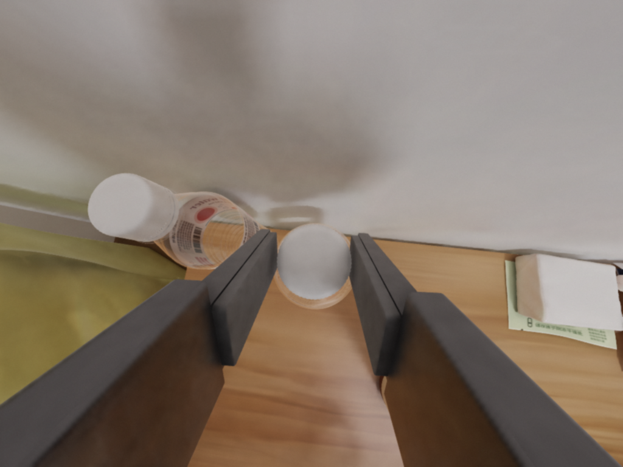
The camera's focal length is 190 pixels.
- How far does the white tissue pack at (572, 294) sit to either side of the jaws?
- Right: 0.322 m.
- Tell me the sideways offset of the water bottle at (203, 233) relative to the end effector.
- Left: 0.072 m.
- As the gripper's camera sees it, which way, up or down, to aim at the white tissue pack at (572, 294)?
- Down.
